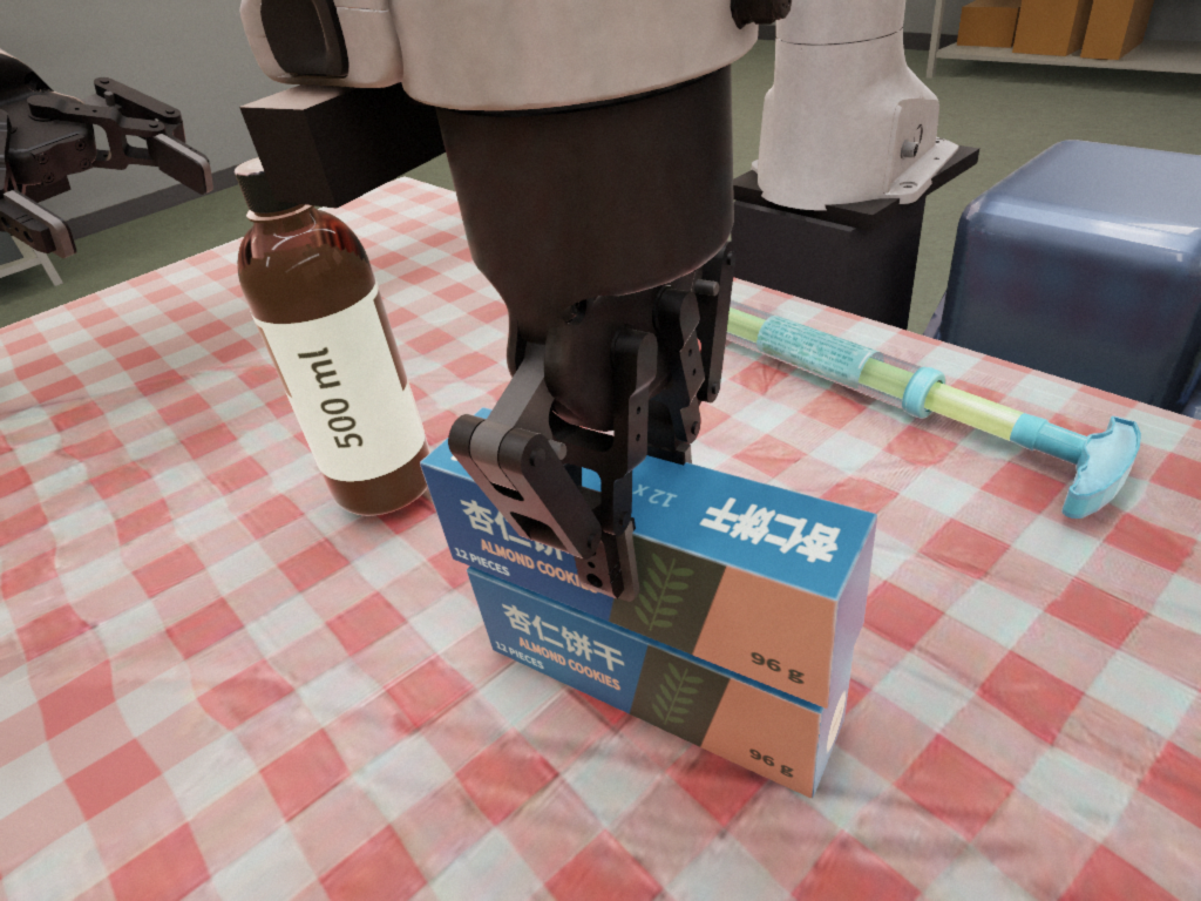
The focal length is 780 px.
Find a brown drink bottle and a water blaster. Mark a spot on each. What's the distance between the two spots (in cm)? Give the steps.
Brown drink bottle: pixel (319, 318), depth ≈ 38.4 cm
Water blaster: pixel (1097, 472), depth ≈ 40.3 cm
Difference in the image plane ≈ 40.4 cm
Depth difference = 40.3 - 38.4 = 1.9 cm
Straight-line distance = sqrt(difference in the image plane^2 + depth difference^2) = sqrt(40.4^2 + 1.9^2) = 40.4 cm
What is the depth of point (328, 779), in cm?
33.7
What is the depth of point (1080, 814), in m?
0.290
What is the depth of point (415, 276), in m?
0.746
